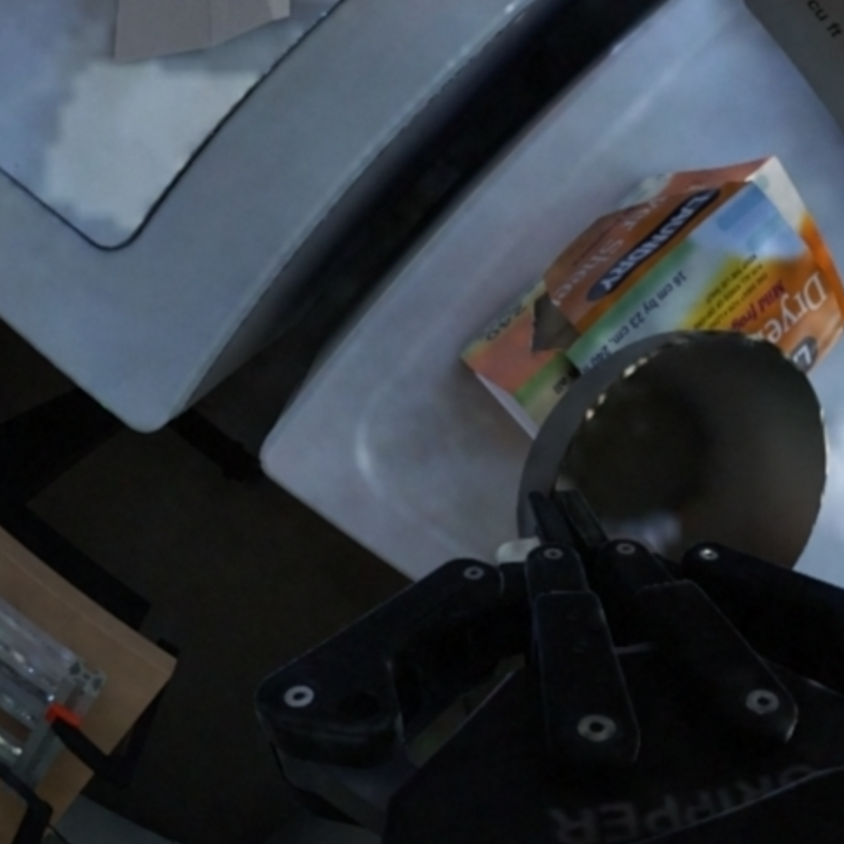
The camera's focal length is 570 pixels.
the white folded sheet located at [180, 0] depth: 245 mm.
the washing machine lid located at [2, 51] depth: 233 mm.
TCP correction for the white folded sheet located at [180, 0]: Left 189 mm, then up 257 mm.
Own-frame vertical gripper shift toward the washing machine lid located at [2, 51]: Up.
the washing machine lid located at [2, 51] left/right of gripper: Left.
